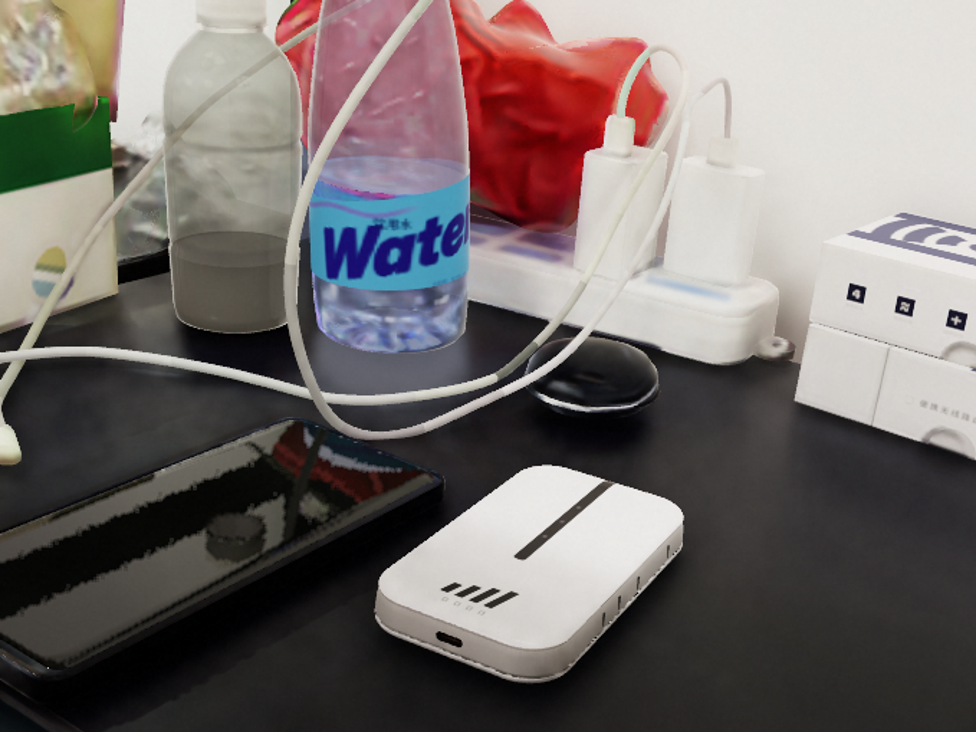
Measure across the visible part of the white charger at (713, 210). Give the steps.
Actual size ≈ 6.7 cm
Opposite edges: (703, 280), (725, 138)
Size in the image = √((725 − 703)² + (280 − 138)²) = 144 px
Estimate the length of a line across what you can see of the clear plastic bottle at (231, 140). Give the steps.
Actual size ≈ 13.0 cm
Opposite edges: (231, 33), (231, 333)
Size in the image = 333 − 33 = 300 px
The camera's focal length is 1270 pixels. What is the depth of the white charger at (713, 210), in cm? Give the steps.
Depth = focal length × actual size / size in the image = 1270 × 6.7 / 144 = 59.1 cm
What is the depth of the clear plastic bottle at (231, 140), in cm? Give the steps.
Depth = focal length × actual size / size in the image = 1270 × 13.0 / 300 = 55.0 cm
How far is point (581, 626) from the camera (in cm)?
35.6
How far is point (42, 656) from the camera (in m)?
0.328
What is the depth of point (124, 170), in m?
0.702
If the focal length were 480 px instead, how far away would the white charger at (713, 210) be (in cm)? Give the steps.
Depth = focal length × actual size / size in the image = 480 × 6.7 / 144 = 22.3 cm
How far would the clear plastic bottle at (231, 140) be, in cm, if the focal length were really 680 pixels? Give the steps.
Depth = focal length × actual size / size in the image = 680 × 13.0 / 300 = 29.5 cm
